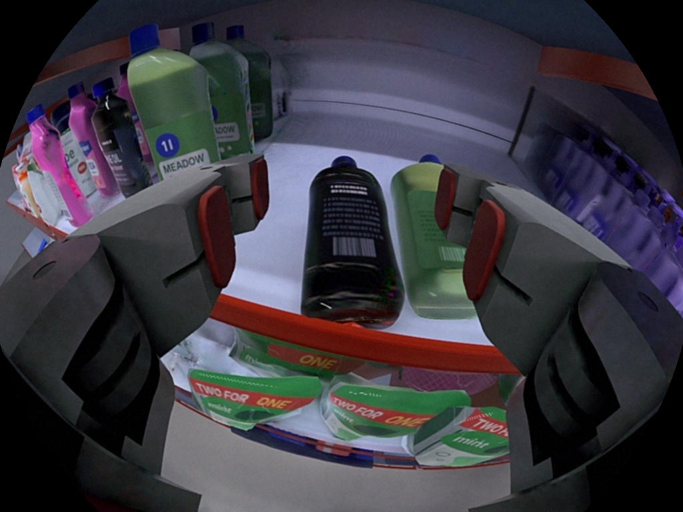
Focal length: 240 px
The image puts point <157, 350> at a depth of 5 cm.
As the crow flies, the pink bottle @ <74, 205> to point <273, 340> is 38 cm.
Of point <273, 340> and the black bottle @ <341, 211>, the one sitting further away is point <273, 340>.
